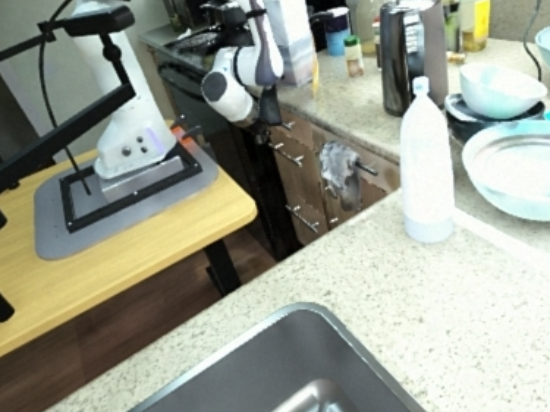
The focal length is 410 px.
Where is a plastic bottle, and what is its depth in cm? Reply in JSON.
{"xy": [427, 223], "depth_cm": 58.2}
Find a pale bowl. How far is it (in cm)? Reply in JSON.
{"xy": [514, 87], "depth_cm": 77.7}
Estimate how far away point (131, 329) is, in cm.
172.4
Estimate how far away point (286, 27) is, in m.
1.150
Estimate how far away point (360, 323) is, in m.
0.523
